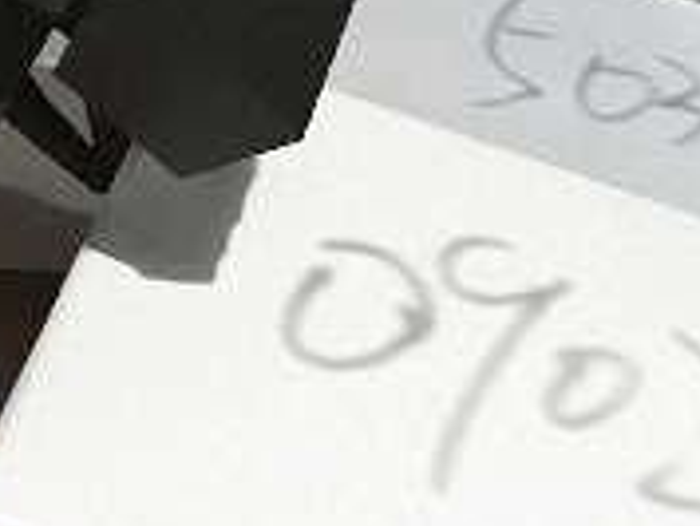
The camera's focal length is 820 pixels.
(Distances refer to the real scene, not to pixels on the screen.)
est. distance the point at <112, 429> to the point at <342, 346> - 5.5 cm
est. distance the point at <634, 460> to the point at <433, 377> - 5.2 cm
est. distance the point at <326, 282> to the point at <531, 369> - 5.4 cm
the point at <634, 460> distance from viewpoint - 19.2 cm
